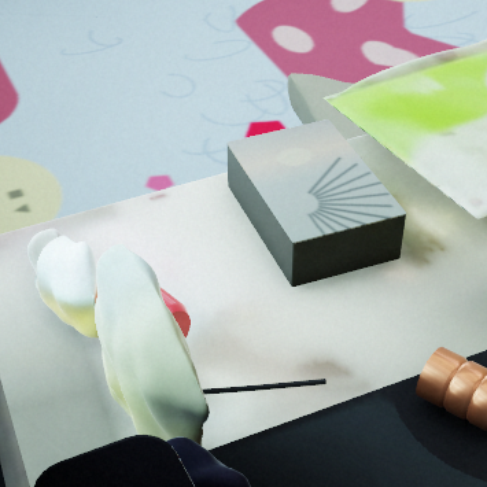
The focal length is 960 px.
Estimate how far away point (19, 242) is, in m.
0.470
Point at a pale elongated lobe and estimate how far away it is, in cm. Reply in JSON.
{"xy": [154, 361], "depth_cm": 32.0}
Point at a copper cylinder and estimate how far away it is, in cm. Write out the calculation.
Pixel: (445, 376)
Edge pixels: (454, 415), (480, 365)
Span in pixels = √((480 - 454)² + (415 - 365)²) = 56 px
True span ≈ 2.2 cm
Distance = focal length × true span / span in pixels = 960 × 2.2 / 56 = 37.7 cm
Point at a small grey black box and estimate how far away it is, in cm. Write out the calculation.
Pixel: (303, 181)
Edge pixels: (248, 217), (381, 182)
Span in pixels = √((381 - 248)² + (217 - 182)²) = 138 px
True span ≈ 6.7 cm
Distance = focal length × true span / span in pixels = 960 × 6.7 / 138 = 46.6 cm
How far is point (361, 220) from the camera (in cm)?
43.3
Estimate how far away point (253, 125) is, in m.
1.488
